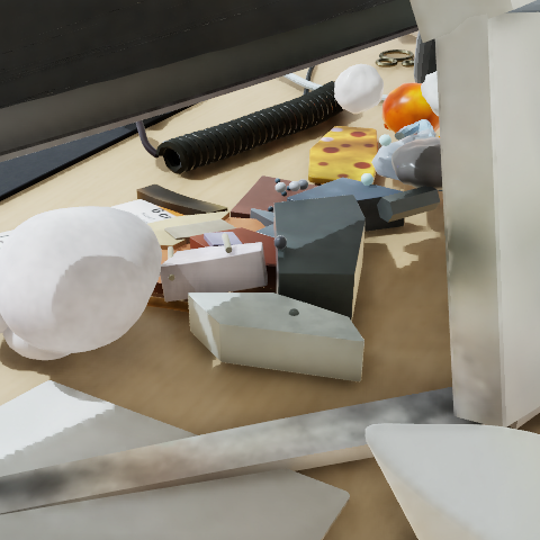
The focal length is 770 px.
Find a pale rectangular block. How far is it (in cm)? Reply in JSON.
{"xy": [226, 276], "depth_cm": 32.2}
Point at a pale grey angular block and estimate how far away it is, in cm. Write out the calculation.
Pixel: (250, 335)
Edges: (270, 368), (280, 294)
Size in the image = √((280 - 270)² + (368 - 294)²) = 75 px
True size ≈ 3.0 cm
Distance from the camera = focal length × true size / size in the image = 770 × 3.0 / 75 = 30.8 cm
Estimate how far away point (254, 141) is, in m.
0.474
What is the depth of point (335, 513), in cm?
22.8
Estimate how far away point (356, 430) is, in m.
0.251
